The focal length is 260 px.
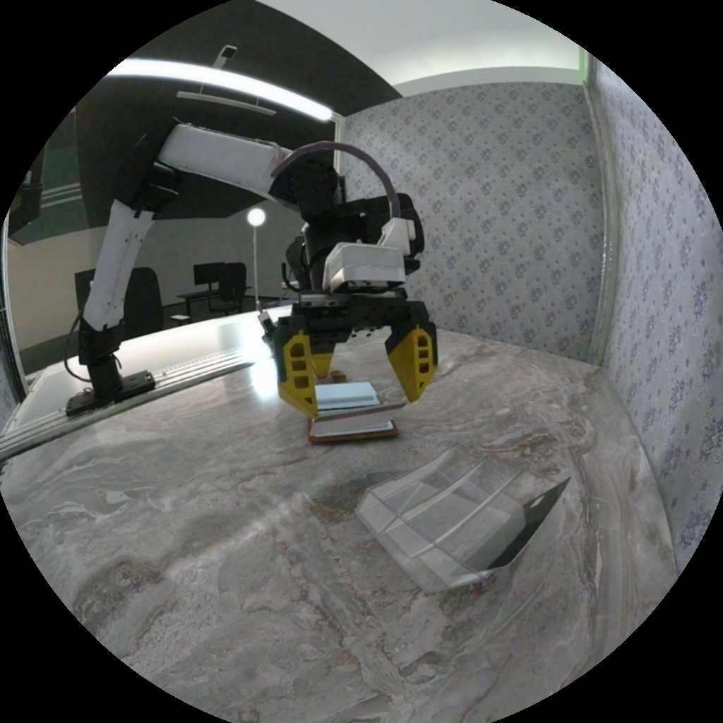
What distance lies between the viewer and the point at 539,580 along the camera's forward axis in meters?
0.114

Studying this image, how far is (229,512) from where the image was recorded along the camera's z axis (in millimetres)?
182

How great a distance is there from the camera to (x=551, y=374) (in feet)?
1.578

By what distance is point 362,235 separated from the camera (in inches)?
9.97

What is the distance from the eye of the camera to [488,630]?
0.089 m

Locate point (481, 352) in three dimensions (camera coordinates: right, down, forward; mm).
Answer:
(298, -22, 613)

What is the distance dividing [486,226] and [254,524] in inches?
35.21

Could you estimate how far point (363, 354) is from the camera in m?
0.584

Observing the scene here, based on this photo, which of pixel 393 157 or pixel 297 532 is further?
pixel 393 157

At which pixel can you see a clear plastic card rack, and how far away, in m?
(456, 510), 0.174 m

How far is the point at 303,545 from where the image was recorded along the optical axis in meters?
0.163

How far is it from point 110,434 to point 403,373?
0.404 meters

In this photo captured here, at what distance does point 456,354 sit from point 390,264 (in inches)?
19.11

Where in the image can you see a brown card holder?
[359,395]

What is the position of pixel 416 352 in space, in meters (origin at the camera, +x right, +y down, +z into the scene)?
(0.047, -0.008, 0.223)

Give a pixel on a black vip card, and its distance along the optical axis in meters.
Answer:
[511, 535], 0.111 meters

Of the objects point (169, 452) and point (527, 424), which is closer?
point (169, 452)

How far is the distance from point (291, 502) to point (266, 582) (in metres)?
0.080

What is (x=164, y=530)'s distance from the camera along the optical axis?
0.147 meters

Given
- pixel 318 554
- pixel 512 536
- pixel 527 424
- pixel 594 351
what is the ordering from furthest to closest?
pixel 594 351 → pixel 527 424 → pixel 318 554 → pixel 512 536

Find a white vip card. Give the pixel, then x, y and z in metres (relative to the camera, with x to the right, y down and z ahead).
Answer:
(344, 418), at (-0.015, 0.049, 0.224)
